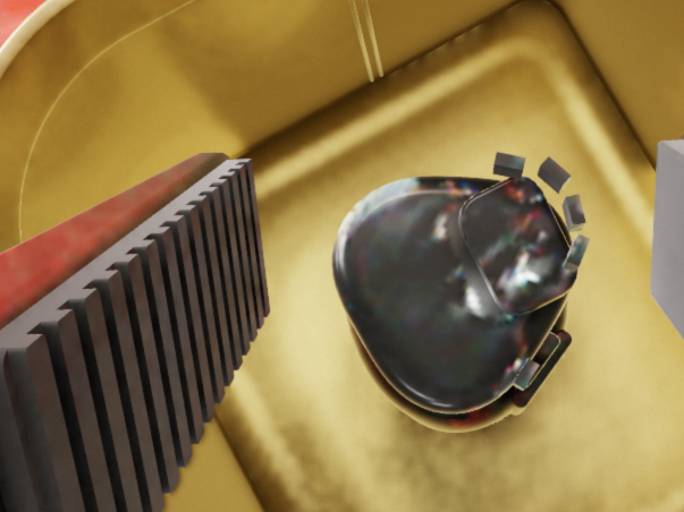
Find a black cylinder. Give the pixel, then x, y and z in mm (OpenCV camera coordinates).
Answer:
[445,340], at (16, 13, 133)

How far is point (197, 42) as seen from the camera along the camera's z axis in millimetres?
170

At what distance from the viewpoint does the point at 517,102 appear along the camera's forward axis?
21.8 cm

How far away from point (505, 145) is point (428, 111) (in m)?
0.02

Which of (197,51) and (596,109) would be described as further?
(596,109)

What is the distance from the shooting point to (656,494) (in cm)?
19.5

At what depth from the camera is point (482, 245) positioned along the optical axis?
131 mm

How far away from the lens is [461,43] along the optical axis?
0.22m

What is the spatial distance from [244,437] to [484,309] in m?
0.10

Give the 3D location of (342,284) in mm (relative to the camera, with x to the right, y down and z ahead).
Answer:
(0, 5, 137)

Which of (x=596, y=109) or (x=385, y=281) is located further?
(x=596, y=109)

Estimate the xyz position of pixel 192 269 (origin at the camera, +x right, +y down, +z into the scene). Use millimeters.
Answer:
(-14, 1, 81)

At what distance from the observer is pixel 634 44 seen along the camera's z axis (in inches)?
7.33

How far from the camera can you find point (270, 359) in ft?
0.70

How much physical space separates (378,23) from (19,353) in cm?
16.1

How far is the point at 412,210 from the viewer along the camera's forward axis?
0.451 feet

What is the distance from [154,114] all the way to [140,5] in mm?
38
